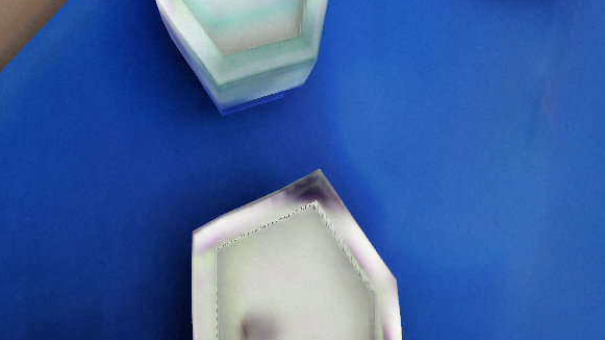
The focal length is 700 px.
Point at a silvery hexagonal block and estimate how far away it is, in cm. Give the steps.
Pixel: (311, 296)
Opposite edges: (191, 308), (398, 308)
Apparent span = 398 - 191 = 207 px
Physical span ~ 3.4 cm
Distance = focal length * physical span / apparent span = 700 * 3.4 / 207 = 11.5 cm
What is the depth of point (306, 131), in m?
0.176
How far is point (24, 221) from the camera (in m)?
0.174
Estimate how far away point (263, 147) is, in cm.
17.6
